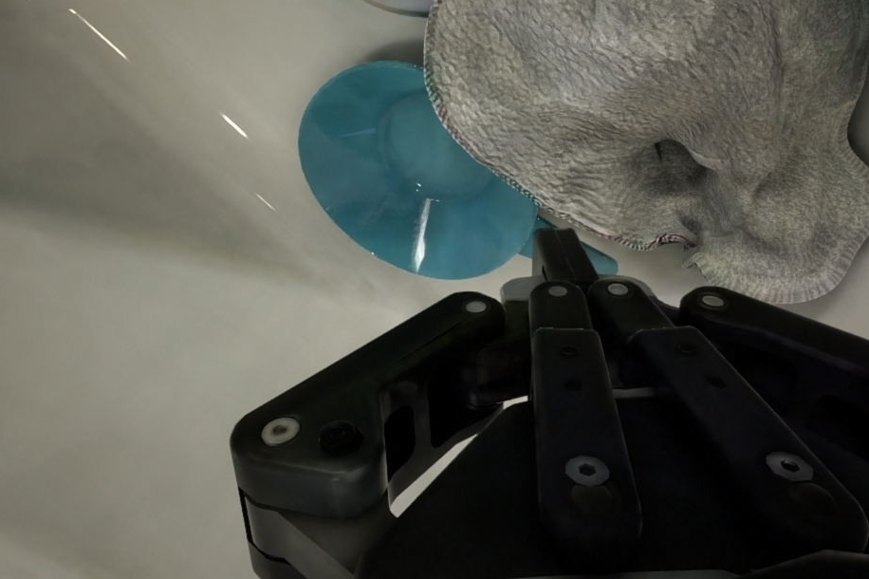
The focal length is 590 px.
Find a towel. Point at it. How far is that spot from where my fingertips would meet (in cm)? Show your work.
Where the fingertips would meet: at (552, 258), depth ≈ 17.4 cm
Towel: at (763, 52), depth ≈ 15.3 cm
Forward = object depth - fingertip depth = 15.3 - 17.4 = -2.1 cm
Right of the fingertips ≈ 5.2 cm
Down from the fingertips ≈ -5.4 cm
Total distance = √(forward² + right² + down²) = √((-2.1)² + 5.2² + (-5.4)²) = 7.8 cm
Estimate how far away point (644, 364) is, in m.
0.100
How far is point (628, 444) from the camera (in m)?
0.087
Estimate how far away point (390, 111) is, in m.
0.256
